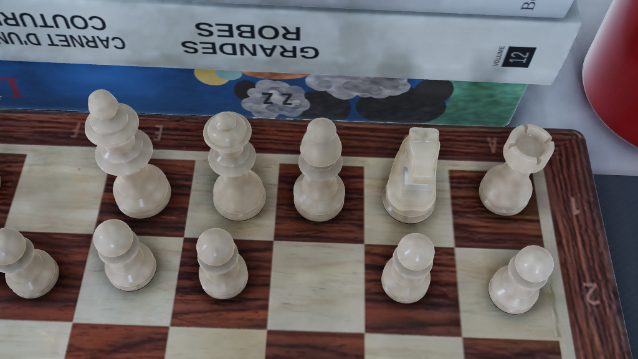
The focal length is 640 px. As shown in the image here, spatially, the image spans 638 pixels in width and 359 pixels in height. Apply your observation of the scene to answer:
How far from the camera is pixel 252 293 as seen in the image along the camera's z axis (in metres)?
0.203

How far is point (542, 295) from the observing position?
20.5 centimetres

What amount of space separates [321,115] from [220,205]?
3.00 inches

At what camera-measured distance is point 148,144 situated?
19.6 centimetres

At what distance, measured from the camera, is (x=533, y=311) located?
7.95 inches

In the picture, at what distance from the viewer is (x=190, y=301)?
20.2cm

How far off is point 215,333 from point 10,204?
8.6 cm

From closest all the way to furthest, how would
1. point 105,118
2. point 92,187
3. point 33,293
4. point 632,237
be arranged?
point 105,118 < point 33,293 < point 92,187 < point 632,237

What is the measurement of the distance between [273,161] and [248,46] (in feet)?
0.141

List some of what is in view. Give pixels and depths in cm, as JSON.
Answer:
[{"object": "white knight", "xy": [405, 197], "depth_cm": 20.5}, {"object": "white bishop", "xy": [316, 186], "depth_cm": 20.4}, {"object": "white queen", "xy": [232, 146], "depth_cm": 18.2}, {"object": "fashion book", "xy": [511, 51], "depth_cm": 22.8}, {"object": "white king", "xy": [118, 126], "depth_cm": 17.9}, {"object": "white pawn", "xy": [41, 275], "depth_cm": 19.7}]

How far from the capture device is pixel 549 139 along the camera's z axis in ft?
0.641

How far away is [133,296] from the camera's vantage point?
202mm

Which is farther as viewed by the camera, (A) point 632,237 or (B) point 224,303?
(A) point 632,237

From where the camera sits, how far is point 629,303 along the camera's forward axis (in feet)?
0.765

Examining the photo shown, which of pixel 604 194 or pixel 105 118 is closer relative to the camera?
pixel 105 118

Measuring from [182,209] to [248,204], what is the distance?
0.081 feet

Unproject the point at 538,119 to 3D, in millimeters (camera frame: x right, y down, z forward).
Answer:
(95, -26, 276)

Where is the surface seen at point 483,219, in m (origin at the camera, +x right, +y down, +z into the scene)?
(0.056, 0.014, 0.218)
